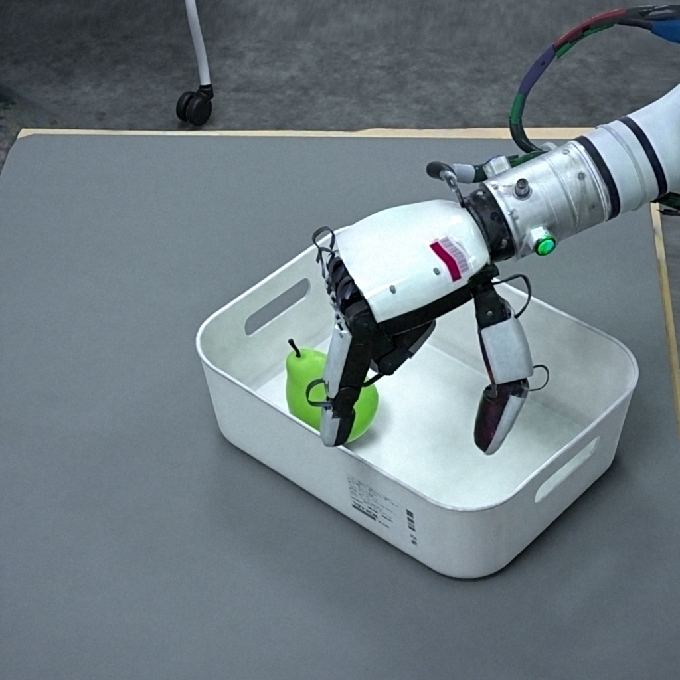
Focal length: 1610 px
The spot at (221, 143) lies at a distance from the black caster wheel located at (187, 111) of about 1.37 metres.
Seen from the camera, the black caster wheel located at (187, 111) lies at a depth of 2.91 metres.
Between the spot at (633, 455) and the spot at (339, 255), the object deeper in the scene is the spot at (633, 455).
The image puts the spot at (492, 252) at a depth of 1.03 metres.
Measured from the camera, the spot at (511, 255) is 1.04 metres away.
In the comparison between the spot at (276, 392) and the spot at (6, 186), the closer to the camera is the spot at (276, 392).
